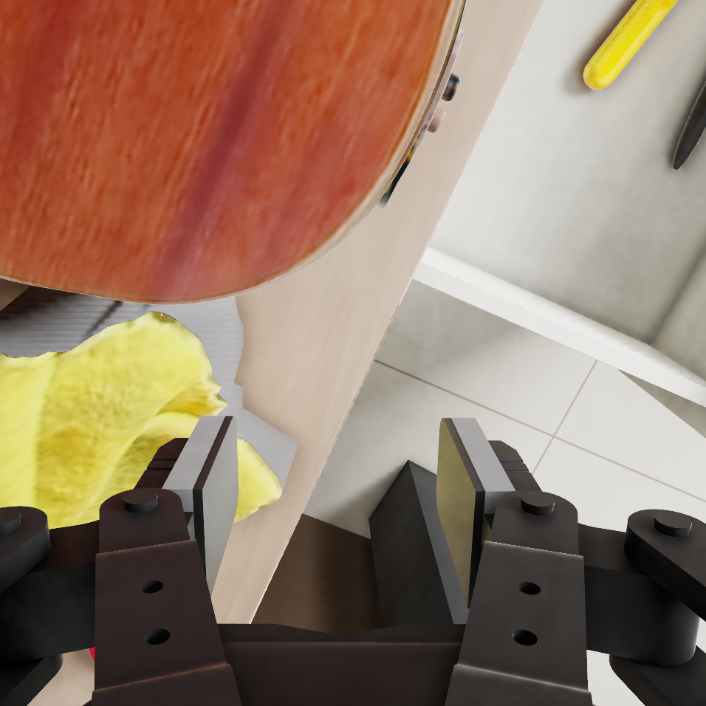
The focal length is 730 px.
Could you work out the distance between the yellow screwdriver seen at (656, 3) and the spot at (587, 236)? [millimeters] Return JSON. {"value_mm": 143}
Could you work out the distance between the spot at (610, 176) and the spot at (570, 171)? [millimeters] Return JSON. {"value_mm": 27}
Could you work out the distance between the spot at (129, 104) and the spot at (419, 408)? [millimeters] Return JSON. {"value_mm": 1146}
